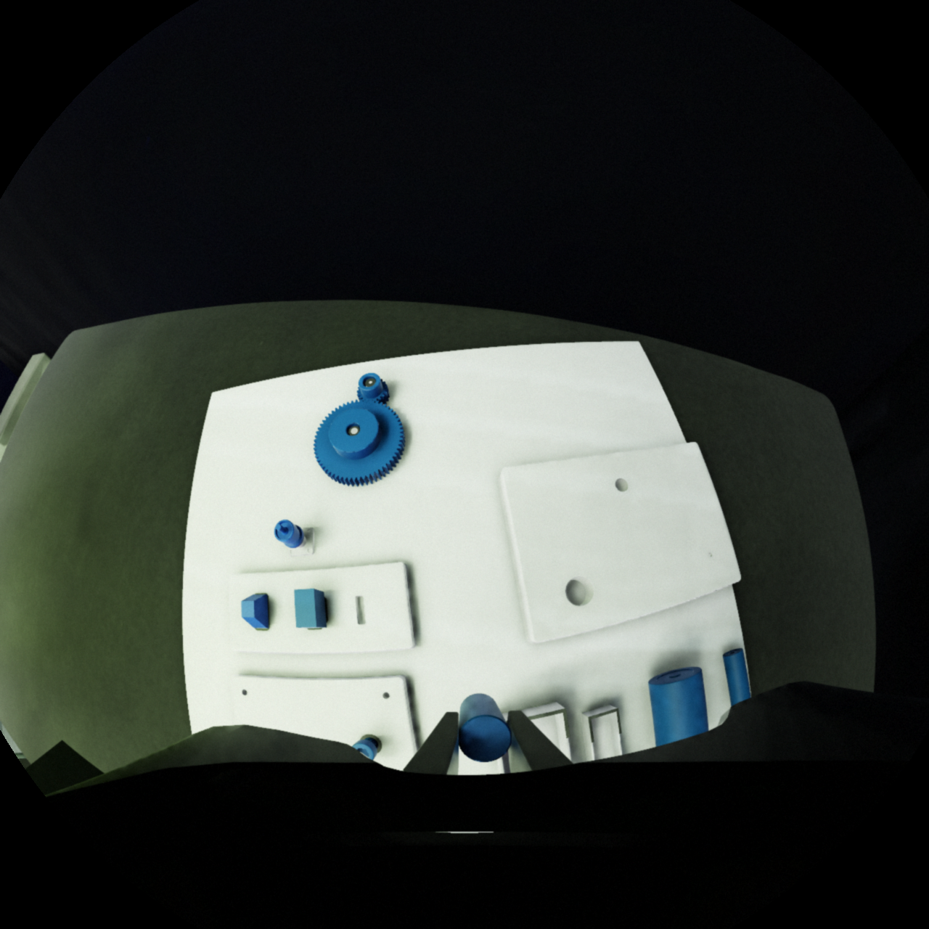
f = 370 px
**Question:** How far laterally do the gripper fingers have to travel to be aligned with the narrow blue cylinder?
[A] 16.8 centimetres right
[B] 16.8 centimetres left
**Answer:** A

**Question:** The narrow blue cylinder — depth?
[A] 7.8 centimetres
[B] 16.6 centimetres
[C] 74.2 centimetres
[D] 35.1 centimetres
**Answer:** B

